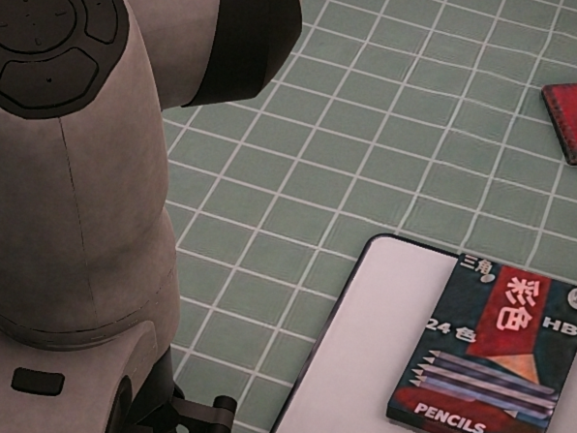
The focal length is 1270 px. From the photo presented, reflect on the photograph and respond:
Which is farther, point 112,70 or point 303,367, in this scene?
point 303,367

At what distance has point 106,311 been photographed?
0.518m

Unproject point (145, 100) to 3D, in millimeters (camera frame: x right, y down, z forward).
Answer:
(-53, -43, 467)

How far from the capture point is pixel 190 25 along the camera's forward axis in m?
0.538

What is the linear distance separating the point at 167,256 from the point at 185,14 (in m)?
0.103

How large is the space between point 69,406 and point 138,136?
12.3 centimetres

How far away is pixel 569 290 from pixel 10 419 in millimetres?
441

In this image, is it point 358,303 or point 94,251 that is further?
point 358,303

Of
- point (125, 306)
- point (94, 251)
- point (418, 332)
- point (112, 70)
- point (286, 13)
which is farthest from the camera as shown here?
point (418, 332)

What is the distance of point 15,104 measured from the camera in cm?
43.8

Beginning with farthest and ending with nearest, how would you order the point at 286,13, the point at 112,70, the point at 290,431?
the point at 290,431
the point at 286,13
the point at 112,70

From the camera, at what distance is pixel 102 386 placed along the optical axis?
0.522 m

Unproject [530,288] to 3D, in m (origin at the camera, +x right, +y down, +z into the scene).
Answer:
(0.159, 0.047, 0.840)

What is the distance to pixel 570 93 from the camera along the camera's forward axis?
38.73 inches

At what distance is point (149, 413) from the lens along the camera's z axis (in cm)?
60.1

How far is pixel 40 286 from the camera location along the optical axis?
0.503m

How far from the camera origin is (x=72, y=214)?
46.8cm

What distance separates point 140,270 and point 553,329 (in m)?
0.380

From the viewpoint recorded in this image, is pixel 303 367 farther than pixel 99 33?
Yes

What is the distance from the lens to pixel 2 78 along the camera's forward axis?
438 mm

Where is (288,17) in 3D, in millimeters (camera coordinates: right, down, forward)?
(0, -87, 559)

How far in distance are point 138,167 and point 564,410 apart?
0.418m

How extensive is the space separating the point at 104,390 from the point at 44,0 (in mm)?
163
